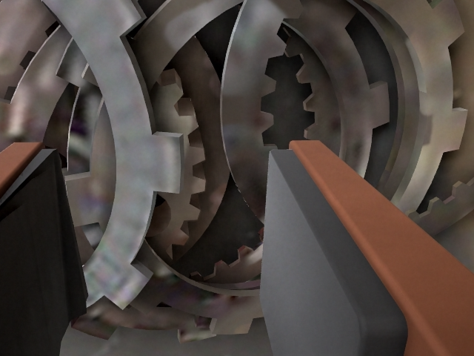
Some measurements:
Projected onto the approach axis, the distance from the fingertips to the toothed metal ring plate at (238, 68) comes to 2 in.
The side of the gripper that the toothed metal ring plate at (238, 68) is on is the right.
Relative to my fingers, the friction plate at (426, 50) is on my right.
